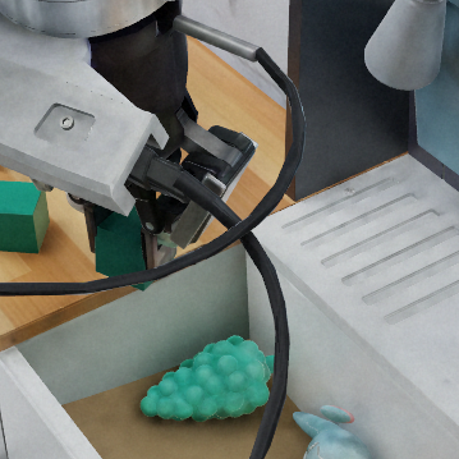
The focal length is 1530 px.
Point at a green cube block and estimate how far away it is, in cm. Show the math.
Position in the image: (22, 217)
Endpoints: (14, 251), (19, 181)
Apparent span = √((19 - 14)² + (251 - 181)²) = 70 px
Actual span ≈ 4.0 cm
Distance = focal length · actual span / apparent span = 1530 · 4.0 / 70 = 87.4 cm
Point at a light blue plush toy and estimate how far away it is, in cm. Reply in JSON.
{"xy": [333, 446], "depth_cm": 83.3}
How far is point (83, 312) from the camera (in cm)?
84.8
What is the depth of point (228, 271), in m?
0.890
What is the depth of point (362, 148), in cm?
89.1
